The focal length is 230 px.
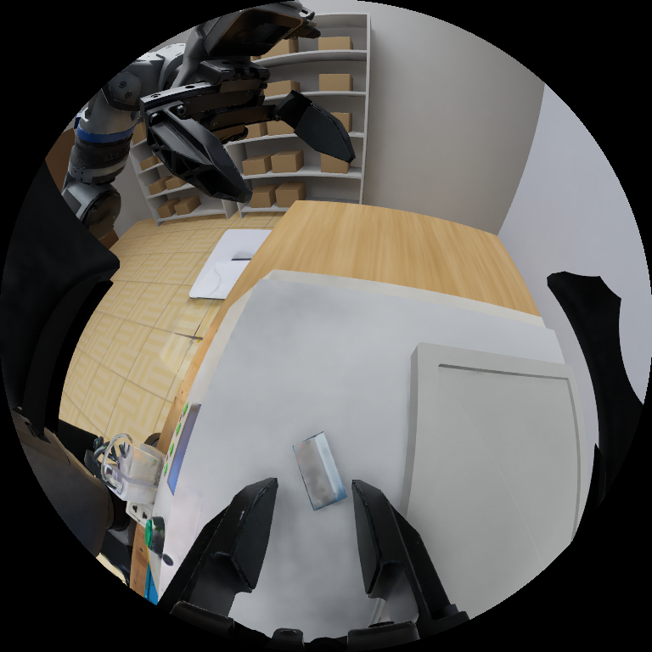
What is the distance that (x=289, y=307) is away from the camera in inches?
6.38

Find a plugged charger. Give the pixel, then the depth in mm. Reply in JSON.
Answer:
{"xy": [139, 489], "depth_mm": 121}

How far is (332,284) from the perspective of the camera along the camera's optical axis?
193 mm

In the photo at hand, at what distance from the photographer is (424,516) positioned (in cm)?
6.5

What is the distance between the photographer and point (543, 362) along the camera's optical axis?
105 millimetres

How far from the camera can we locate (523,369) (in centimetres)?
10.3

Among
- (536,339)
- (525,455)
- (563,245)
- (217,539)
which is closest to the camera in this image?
(217,539)

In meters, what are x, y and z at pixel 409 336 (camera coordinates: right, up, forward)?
(0.057, -0.007, 0.146)

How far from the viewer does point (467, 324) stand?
15.1cm

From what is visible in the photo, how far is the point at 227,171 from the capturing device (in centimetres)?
6.8

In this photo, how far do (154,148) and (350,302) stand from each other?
161mm

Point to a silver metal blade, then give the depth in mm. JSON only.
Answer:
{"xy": [322, 463], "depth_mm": 99}

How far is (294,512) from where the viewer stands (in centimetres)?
8.5

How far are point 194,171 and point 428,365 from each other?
144 mm

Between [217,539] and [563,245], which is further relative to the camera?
[563,245]

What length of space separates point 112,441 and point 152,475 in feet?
0.228

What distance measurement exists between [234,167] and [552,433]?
22.3cm

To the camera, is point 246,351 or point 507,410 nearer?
point 507,410

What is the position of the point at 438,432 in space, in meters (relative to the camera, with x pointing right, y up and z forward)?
(0.052, -0.049, 0.088)
